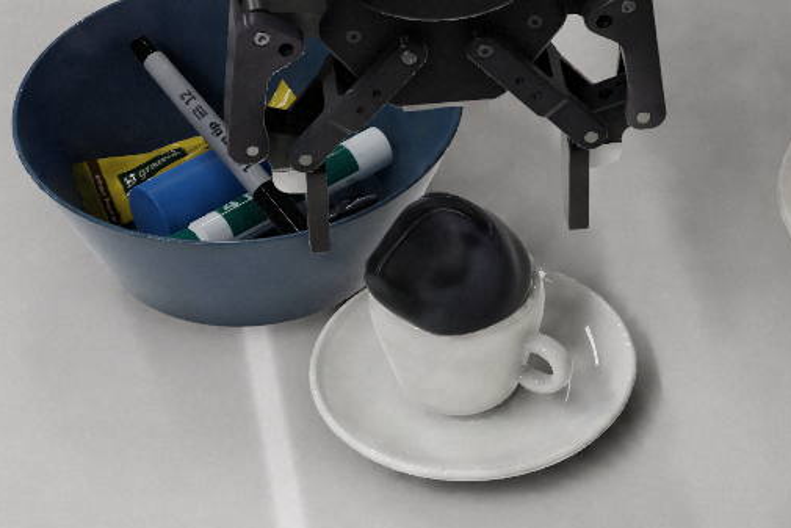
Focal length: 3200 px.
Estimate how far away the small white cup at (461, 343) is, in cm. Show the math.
Physical size ≈ 5.6 cm
Edges: (390, 361), (540, 324)
Apparent size = √((540 − 390)² + (361 − 324)²) = 154 px
Distance = focal length × physical size / apparent size = 3200 × 5.6 / 154 = 116.4 cm
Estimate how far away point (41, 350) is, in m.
1.24
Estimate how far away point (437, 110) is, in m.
1.26
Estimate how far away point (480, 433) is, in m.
1.18
